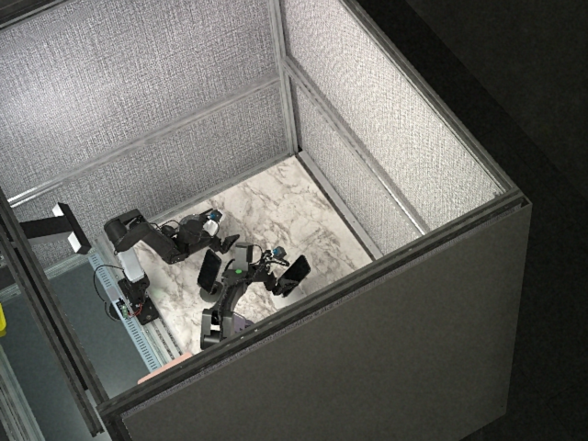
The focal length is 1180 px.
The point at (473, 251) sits 280 centimetres from the camera.
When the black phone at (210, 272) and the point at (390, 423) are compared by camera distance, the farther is the black phone at (210, 272).
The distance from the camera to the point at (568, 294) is 470 centimetres.
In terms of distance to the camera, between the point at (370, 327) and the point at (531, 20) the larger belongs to the point at (531, 20).
